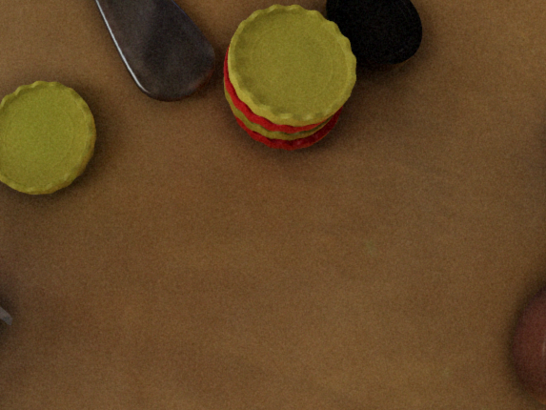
Q1. Tell me how far into the scene the yellow chip at [294, 88] sits, measured from the camera. Reply in plain English.
A1. About 11.0 centimetres from the camera.

Q2. Give me the depth of the point at [83, 196]. Reply in plain English.
A2. Around 11.8 centimetres.

Q3. Range to the point at [179, 358]? Reply in plain English.
A3. About 11.7 centimetres from the camera.

Q4. the depth at the point at [421, 60]? Reply in plain English.
A4. I'd say 14.2 centimetres.

Q5. What depth does the camera see the point at [93, 231] at? Reply in plain English.
A5. Depth: 11.7 centimetres.

Q6. Roughly how far is the point at [396, 219] from the yellow chip at [294, 88] in the actual scene? Reply in plain English.
A6. Looks like 5.0 centimetres.

